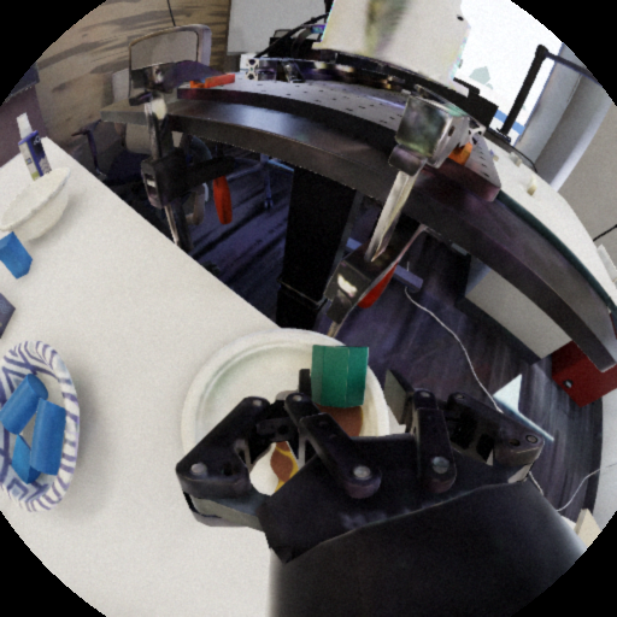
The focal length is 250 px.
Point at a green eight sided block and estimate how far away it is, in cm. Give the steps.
Location: (334, 371)
Edge pixels: (337, 407), (340, 345)
Apparent size = sqrt((340 - 337)^2 + (407 - 345)^2) = 62 px
Real size: about 4.0 cm
Distance = focal length * real size / apparent size = 250 * 4.0 / 62 = 16.1 cm
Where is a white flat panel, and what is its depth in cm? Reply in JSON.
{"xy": [527, 203], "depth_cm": 13.2}
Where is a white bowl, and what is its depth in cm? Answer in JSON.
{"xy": [43, 213], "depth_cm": 20.4}
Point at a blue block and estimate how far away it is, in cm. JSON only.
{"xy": [25, 258], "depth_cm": 19.0}
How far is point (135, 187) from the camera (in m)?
1.379
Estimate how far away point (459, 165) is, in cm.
11.7
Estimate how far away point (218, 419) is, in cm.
16.6
